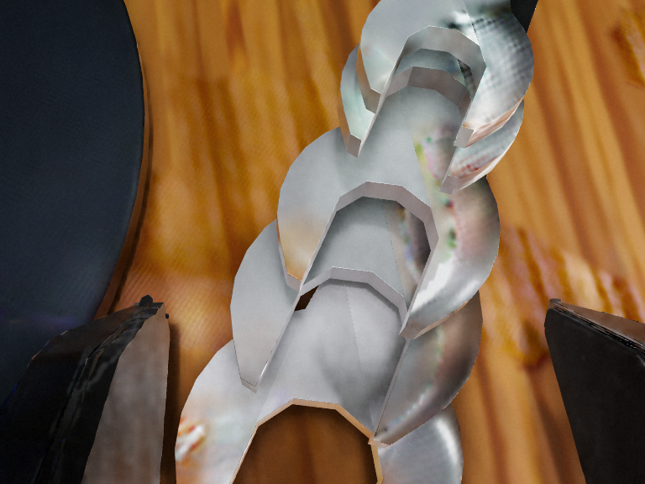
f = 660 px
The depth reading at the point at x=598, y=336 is 90 mm.
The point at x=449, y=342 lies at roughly 103 mm from the camera.
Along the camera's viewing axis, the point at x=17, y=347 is 106 mm out.
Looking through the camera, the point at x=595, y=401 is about 91 mm away.
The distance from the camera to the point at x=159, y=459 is 94 mm.
